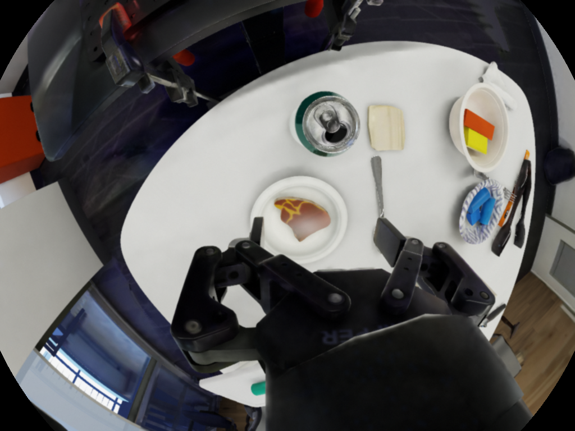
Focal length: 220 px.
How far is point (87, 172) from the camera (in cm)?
99.3
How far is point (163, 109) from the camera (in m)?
0.908
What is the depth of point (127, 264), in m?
0.382
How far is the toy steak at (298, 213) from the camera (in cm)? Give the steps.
Actual size: about 5.9 cm
Edges: (284, 222), (317, 203)
Size in the image = sqrt((317 - 284)^2 + (222 - 203)^2) = 38 px
Depth = focal length * actual size / size in the image = 220 * 5.9 / 38 = 34.2 cm
